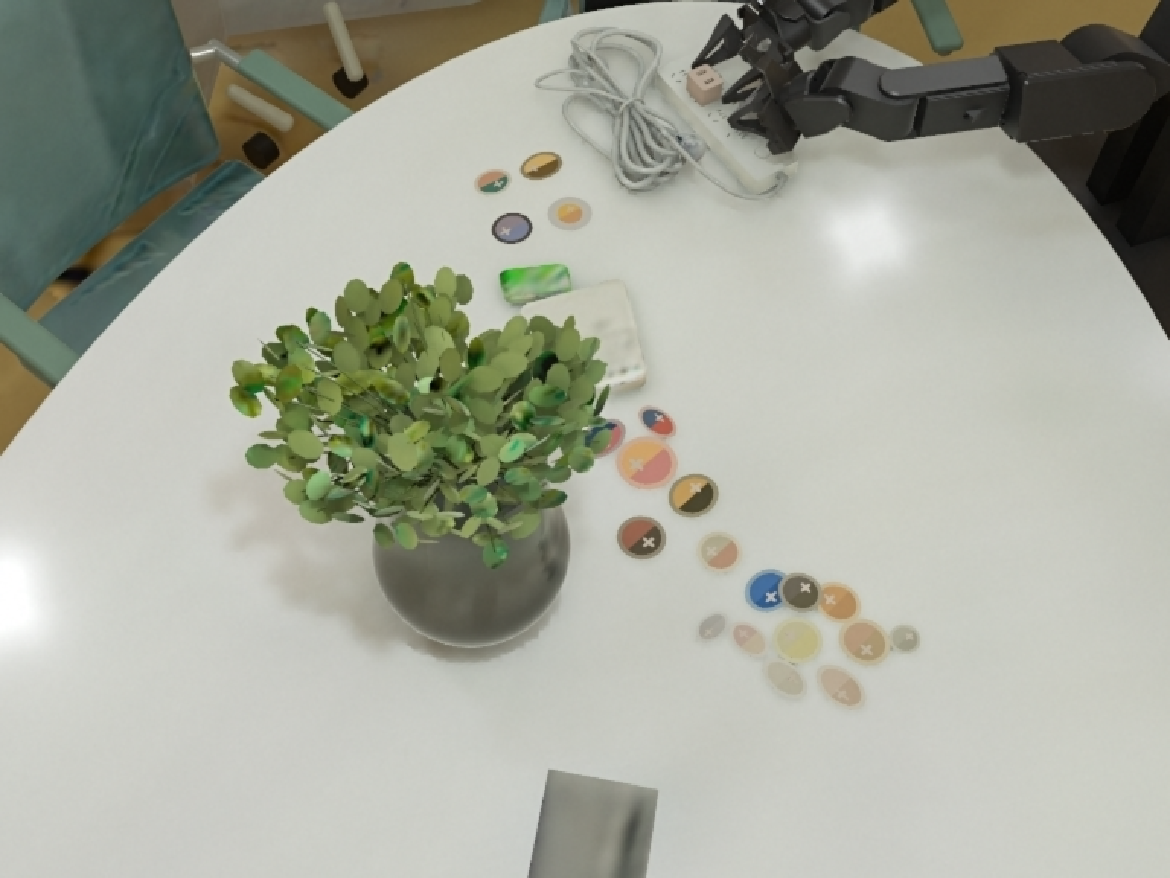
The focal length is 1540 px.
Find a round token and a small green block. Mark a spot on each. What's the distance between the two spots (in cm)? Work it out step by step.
Round token: pixel (794, 688), depth ≈ 159.3 cm
Small green block: pixel (517, 287), depth ≈ 183.9 cm
Difference in the image plane ≈ 53.0 cm
Depth difference = 183.9 - 159.3 = 24.6 cm
Total distance = √(difference in the image plane² + depth difference²) = √(53.0² + 24.6²) = 58.4 cm
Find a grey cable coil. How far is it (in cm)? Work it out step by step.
Pixel: (628, 118)
Opposite edges: (574, 37), (683, 163)
Apparent span = √((683 - 574)² + (163 - 37)²) = 167 px
Actual span ≈ 21.6 cm
Distance = focal length × actual span / apparent span = 1540 × 21.6 / 167 = 199.2 cm
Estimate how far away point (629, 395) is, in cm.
178.3
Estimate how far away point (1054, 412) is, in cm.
178.6
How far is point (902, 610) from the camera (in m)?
1.647
